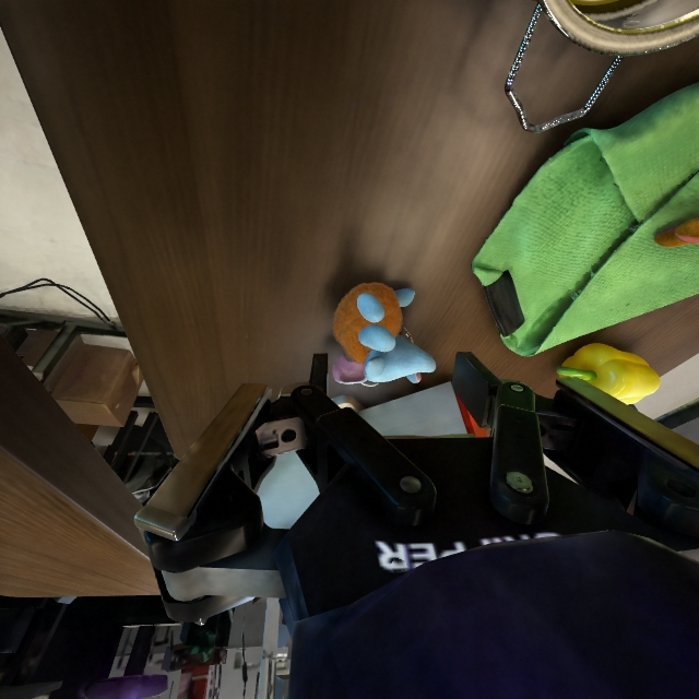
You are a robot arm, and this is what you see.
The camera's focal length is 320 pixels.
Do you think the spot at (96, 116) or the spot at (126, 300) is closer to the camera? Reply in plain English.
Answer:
Of the spot at (126, 300) and the spot at (96, 116), the one nearer the lens is the spot at (96, 116).
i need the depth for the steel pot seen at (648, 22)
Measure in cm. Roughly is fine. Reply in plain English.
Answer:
Seen from the camera, the steel pot seen at (648, 22) lies at a depth of 10 centimeters.
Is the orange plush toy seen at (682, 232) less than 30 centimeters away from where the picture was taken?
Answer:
Yes.
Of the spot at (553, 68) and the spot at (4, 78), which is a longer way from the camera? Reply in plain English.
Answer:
Checking the spot at (553, 68) against the spot at (4, 78), the farther from the camera turns out to be the spot at (4, 78).
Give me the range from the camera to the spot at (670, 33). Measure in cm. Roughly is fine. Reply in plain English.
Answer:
The camera sees the spot at (670, 33) at a depth of 10 centimeters.
